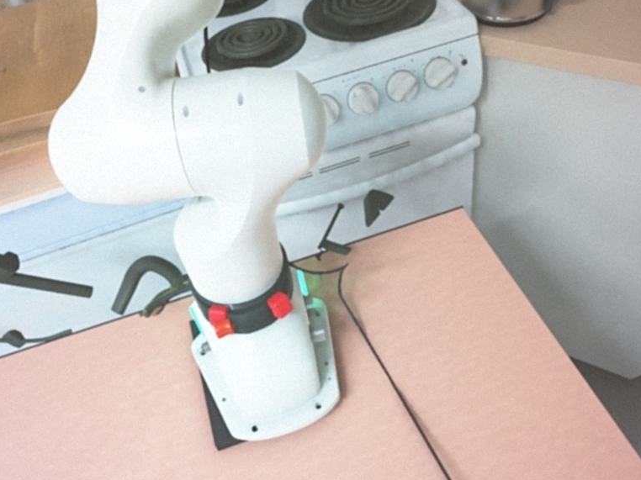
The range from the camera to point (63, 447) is 75 cm.
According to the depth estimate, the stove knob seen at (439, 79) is 103 cm from the camera.
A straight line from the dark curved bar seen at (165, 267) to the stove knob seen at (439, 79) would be 56 cm long.
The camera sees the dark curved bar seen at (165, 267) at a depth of 83 cm.
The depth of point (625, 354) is 149 cm.
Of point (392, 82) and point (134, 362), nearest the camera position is point (134, 362).
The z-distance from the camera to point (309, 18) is 112 cm.
